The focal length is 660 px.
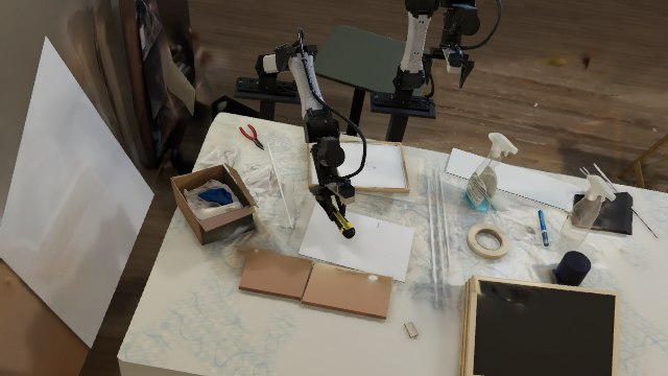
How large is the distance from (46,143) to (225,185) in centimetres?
70.2

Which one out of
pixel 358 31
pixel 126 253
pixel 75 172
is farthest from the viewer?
pixel 358 31

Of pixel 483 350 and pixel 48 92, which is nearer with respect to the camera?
pixel 483 350

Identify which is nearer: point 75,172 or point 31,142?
point 31,142

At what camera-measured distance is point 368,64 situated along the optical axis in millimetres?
2652

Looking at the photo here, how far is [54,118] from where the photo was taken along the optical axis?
2180mm

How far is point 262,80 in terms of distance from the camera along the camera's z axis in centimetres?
217.5

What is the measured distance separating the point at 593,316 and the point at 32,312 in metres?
1.59

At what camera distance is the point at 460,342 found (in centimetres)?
164.1

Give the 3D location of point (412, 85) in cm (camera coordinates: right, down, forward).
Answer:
(25.7, -33.6, 215.6)

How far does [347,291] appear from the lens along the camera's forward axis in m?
1.69

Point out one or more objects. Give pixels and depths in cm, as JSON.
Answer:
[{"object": "reddish-brown slab", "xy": [341, 282], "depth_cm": 170.7}, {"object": "spray bottle", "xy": [478, 181], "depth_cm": 192.3}, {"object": "blue rag", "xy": [215, 192], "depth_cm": 178.9}, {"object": "wooden framed white board", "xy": [406, 189], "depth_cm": 197.3}, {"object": "leaning white board", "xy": [97, 211], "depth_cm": 232.3}, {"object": "cardboard box", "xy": [208, 231], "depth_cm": 171.6}]

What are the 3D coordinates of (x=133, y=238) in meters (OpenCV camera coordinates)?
(-0.762, 0.192, 2.502)

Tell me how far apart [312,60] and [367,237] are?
0.51 meters

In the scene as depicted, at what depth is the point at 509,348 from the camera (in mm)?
1590

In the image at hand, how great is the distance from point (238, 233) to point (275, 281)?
0.625ft

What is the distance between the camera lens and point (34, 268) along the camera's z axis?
6.547ft

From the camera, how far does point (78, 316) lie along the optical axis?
84.65 inches
